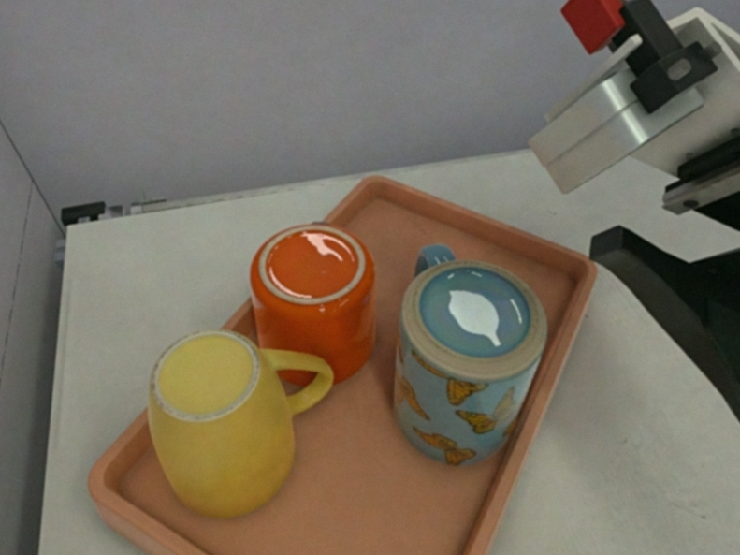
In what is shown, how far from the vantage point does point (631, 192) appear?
605mm

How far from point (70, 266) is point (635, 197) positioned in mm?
551

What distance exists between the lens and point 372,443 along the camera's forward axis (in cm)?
40.2

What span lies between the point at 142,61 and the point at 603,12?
1.540 ft

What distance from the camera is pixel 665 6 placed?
625 millimetres

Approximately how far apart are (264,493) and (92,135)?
399 millimetres

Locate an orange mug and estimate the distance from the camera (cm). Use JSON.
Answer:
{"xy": [312, 300], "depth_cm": 37.0}

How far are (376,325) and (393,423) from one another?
0.275 feet

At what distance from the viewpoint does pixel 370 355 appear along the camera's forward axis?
1.455 ft

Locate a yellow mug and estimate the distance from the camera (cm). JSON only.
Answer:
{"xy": [228, 418], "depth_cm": 30.4}

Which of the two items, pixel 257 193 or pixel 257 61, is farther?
pixel 257 193

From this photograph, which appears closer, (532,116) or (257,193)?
(257,193)

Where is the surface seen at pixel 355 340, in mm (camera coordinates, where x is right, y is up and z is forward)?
(-10, -43, 405)

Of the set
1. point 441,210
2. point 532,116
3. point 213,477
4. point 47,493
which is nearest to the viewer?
point 213,477

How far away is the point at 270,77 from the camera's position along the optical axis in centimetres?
56.9

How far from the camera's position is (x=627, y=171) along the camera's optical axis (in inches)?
24.68

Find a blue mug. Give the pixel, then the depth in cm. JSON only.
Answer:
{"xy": [492, 318], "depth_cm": 33.2}

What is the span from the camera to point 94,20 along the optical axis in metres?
0.494

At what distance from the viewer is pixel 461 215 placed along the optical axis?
20.59 inches

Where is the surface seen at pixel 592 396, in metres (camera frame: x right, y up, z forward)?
(0.172, -0.092, 0.449)
